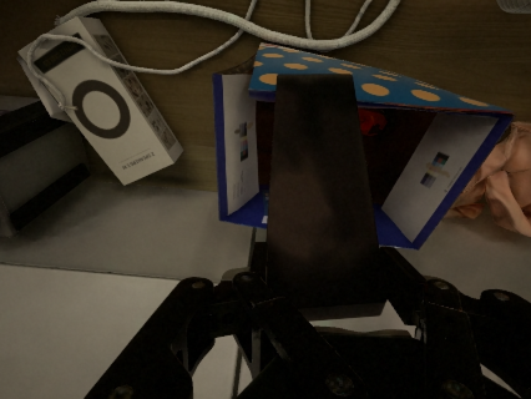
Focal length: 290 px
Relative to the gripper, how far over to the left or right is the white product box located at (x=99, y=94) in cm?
left by 28.8

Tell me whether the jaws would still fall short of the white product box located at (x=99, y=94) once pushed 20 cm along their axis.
Yes

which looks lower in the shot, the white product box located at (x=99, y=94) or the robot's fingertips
The robot's fingertips

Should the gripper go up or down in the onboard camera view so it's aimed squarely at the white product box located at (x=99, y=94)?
up

